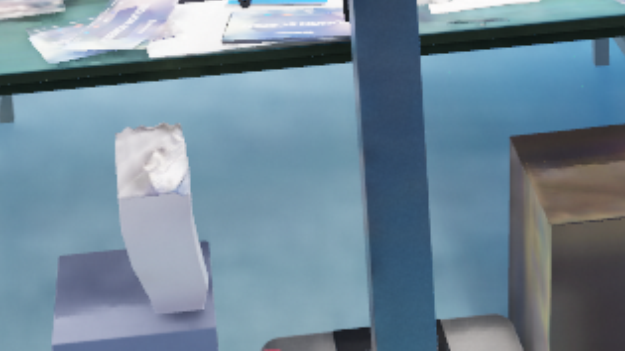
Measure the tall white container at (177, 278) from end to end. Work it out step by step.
Actual span ≈ 33.0 cm
Edge pixels: (142, 125), (174, 311)
Span in the image = √((174 − 142)² + (311 − 125)²) = 189 px
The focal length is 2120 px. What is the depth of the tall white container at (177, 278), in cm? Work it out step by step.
Distance from the camera = focal length × actual span ÷ span in the image = 2120 × 33.0 ÷ 189 = 370.2 cm
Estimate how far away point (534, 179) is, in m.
3.797
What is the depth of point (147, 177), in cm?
364.3
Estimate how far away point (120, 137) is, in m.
3.752
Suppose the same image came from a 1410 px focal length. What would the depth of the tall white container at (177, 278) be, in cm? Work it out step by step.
Distance from the camera = focal length × actual span ÷ span in the image = 1410 × 33.0 ÷ 189 = 246.2 cm
